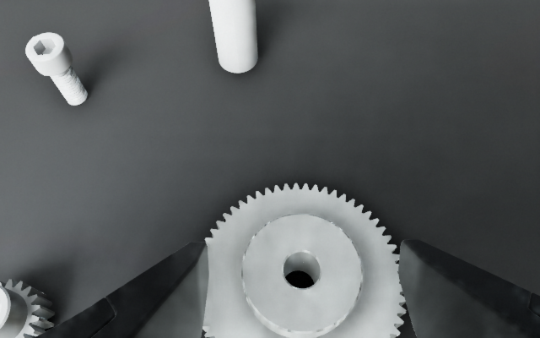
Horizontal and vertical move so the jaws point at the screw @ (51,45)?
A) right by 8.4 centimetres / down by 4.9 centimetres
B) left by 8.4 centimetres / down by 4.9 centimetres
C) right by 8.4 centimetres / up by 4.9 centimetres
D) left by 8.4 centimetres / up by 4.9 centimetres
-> D
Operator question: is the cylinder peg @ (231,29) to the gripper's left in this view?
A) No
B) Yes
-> B
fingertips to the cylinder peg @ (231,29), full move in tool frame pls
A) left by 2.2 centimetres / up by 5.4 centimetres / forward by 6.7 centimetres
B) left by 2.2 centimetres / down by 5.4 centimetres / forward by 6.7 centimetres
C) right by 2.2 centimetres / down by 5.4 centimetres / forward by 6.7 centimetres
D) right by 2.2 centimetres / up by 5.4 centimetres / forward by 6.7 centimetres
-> A
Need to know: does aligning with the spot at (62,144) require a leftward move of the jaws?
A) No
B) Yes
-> B
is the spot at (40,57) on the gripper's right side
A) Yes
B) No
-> B
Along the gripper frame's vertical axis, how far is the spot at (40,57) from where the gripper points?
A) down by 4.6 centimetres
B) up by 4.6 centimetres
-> B
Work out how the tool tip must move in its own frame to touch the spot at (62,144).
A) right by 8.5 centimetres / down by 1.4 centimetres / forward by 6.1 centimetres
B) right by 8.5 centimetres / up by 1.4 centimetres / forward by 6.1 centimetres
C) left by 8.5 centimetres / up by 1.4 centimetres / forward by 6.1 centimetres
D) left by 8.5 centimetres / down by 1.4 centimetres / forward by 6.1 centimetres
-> C
